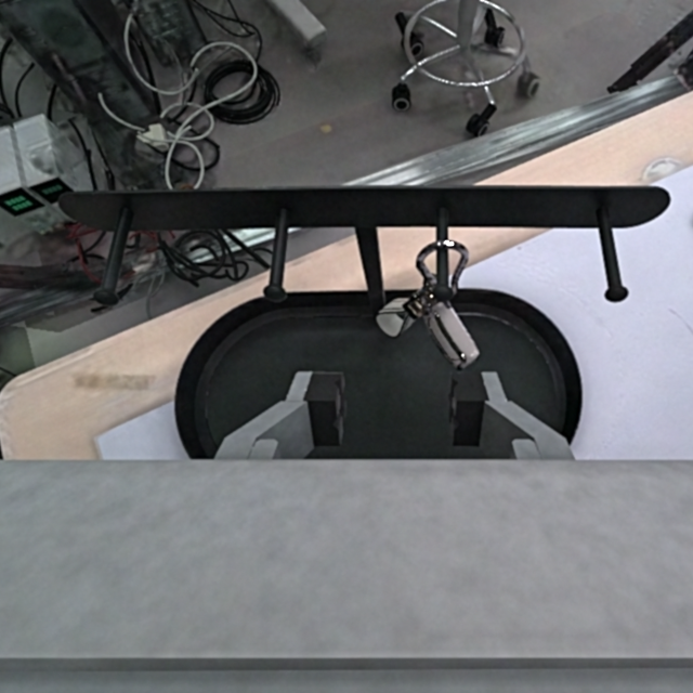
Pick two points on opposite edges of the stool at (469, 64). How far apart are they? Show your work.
Physical size ~ 31.5 cm
Endpoints: (401, 41), (507, 77)
Size in pixels = sqrt((507 - 401)**2 + (77 - 41)**2) = 112 px
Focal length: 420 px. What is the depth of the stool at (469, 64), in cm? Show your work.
Depth = focal length * physical size / size in pixels = 420 * 31.5 / 112 = 118.1 cm
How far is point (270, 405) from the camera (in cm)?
33.2
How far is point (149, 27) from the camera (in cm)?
116.4
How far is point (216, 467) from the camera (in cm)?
8.8
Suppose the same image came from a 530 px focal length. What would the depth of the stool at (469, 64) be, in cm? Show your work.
Depth = focal length * physical size / size in pixels = 530 * 31.5 / 112 = 149.1 cm
